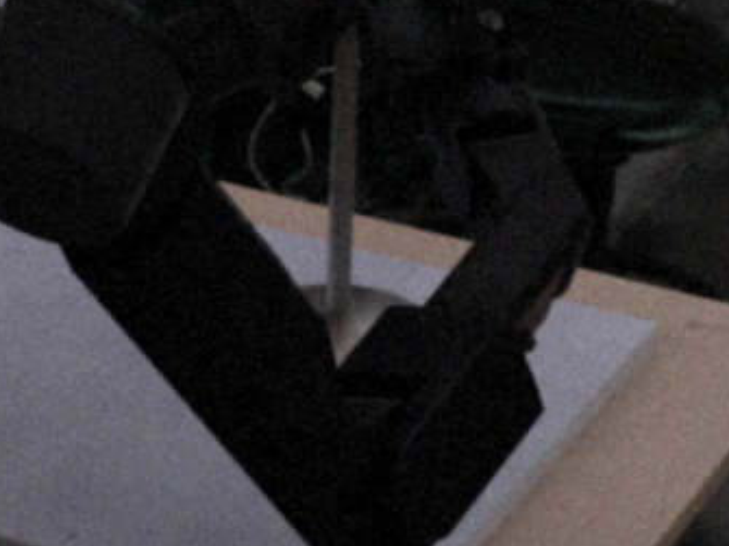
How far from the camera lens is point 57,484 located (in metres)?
2.971

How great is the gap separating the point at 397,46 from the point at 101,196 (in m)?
0.548

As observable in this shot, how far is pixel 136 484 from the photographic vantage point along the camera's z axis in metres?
2.975

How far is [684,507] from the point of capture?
3.012 metres

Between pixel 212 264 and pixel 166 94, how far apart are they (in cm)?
12.0

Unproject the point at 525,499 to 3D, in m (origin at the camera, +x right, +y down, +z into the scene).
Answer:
(0.113, 0.159, 3.013)

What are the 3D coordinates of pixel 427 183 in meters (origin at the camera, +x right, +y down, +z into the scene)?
(0.070, -0.100, 4.784)

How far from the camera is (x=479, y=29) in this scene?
289.5 centimetres

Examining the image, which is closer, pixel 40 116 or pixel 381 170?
pixel 40 116

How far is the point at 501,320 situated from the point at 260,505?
0.314m

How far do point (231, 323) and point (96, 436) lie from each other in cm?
53.1

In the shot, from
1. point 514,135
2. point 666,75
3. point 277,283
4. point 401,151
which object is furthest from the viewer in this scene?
point 401,151

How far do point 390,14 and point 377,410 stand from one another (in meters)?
2.074

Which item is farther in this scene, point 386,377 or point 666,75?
point 666,75

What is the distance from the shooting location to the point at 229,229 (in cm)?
251.4

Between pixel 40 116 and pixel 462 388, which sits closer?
pixel 40 116

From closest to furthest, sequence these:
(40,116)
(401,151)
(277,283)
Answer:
1. (40,116)
2. (277,283)
3. (401,151)

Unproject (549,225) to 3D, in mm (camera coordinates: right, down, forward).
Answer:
(122, -32, 2822)

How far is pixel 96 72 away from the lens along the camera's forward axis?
2.402 meters

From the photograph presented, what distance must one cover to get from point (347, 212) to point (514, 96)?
0.253 meters

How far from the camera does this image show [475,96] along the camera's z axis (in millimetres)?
2897

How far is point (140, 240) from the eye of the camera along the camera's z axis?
2470mm

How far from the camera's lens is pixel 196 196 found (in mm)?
2488
